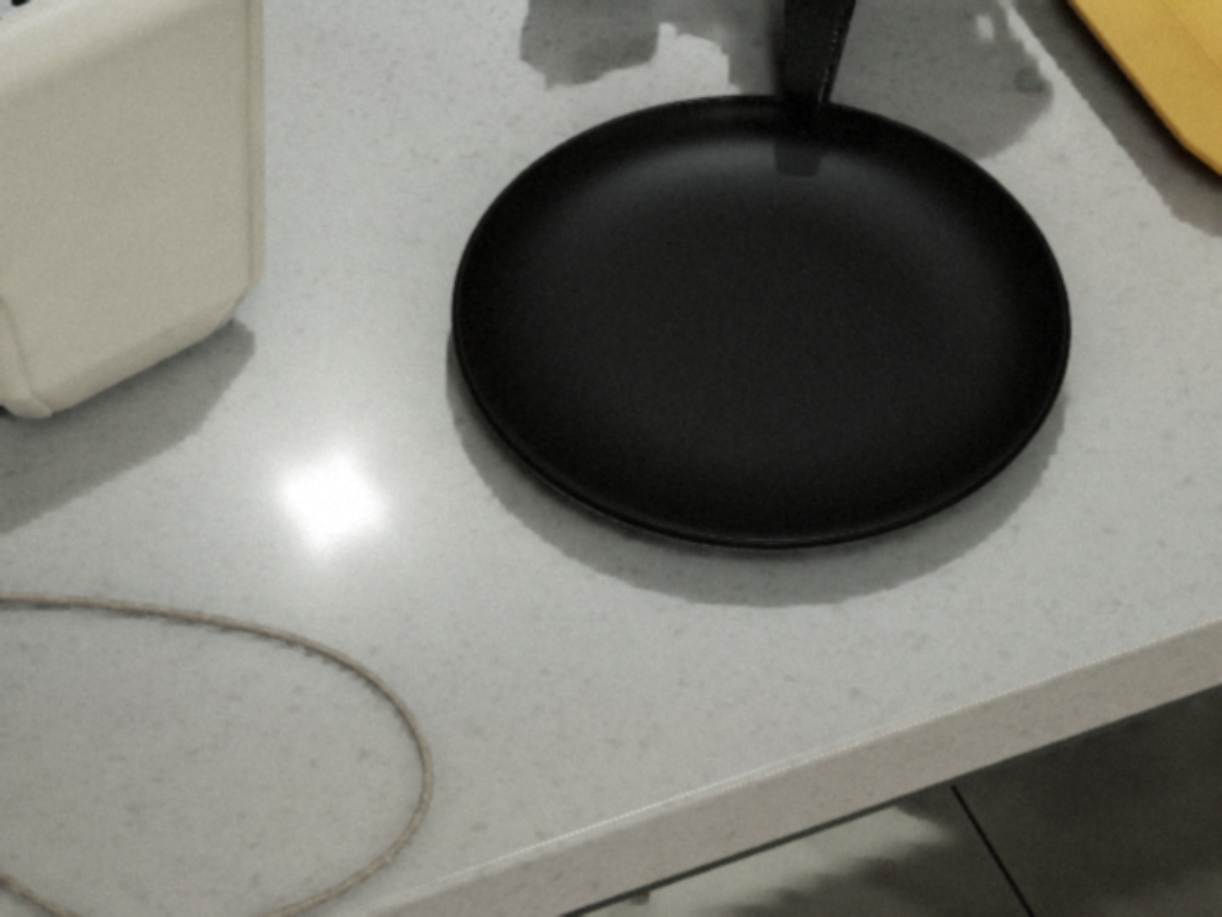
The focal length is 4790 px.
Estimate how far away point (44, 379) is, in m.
1.522
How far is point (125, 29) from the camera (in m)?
1.460
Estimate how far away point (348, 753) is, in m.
1.463
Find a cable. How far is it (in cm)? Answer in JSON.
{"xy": [226, 623], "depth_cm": 149.3}
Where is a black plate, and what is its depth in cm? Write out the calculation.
Position in the image: (927, 327)
Edges: (450, 322), (1071, 322)
Size in the image = 1071 - 450 = 621 px
Physical size ≈ 20.3 cm
Distance = focal length * physical size / size in the image = 4790 * 20.3 / 621 = 156.6 cm
